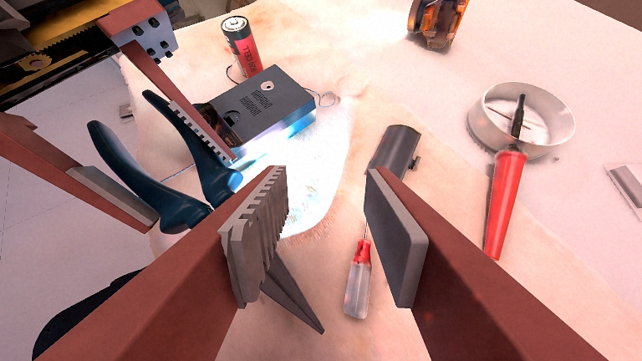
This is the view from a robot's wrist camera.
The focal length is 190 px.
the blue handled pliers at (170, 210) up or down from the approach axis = down
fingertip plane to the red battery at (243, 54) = 20 centimeters
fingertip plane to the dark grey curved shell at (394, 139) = 14 centimeters
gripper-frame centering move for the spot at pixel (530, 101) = right: 24 centimeters; up: 4 centimeters
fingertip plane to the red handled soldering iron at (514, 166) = 10 centimeters
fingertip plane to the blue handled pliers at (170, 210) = 2 centimeters
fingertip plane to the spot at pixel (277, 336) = 2 centimeters
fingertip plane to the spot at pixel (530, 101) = 18 centimeters
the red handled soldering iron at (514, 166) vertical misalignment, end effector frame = down: 2 centimeters
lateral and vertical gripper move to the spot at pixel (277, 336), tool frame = left: 4 centimeters; down: 13 centimeters
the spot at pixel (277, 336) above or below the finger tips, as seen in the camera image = below
